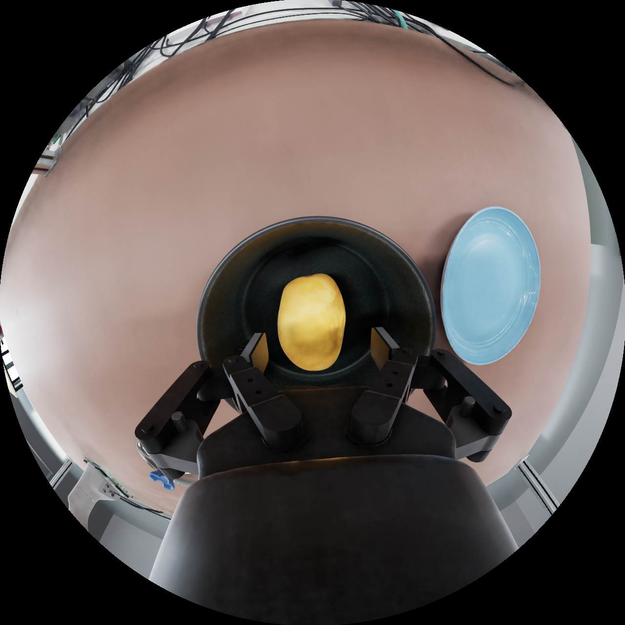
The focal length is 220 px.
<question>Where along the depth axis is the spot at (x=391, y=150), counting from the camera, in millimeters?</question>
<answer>173 millimeters</answer>
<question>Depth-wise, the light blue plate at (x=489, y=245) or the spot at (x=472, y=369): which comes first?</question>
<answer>The light blue plate at (x=489, y=245)</answer>
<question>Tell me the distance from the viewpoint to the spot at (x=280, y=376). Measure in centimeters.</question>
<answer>23.0 centimeters</answer>
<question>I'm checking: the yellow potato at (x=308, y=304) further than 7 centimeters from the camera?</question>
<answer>Yes</answer>
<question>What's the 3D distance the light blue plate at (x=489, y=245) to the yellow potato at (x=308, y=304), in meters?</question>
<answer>0.235 meters</answer>
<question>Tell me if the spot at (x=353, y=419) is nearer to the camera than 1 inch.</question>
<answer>No</answer>
